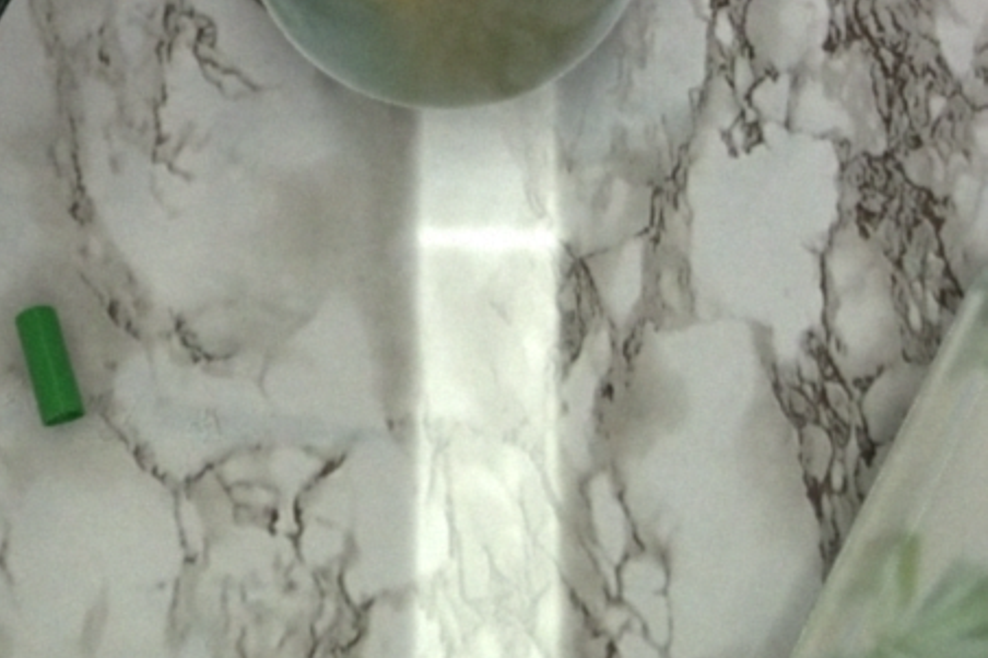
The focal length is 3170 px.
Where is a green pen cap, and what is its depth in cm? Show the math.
Location: (51, 344)
Opposite edges: (32, 306), (65, 422)
Size in pixels = √((65 - 32)² + (422 - 306)²) = 121 px
Real size ≈ 3.2 cm
Depth = focal length · real size / size in pixels = 3170 · 3.2 / 121 = 83.8 cm
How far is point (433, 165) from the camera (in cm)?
87.7
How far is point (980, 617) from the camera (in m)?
0.83
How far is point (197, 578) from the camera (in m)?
0.84
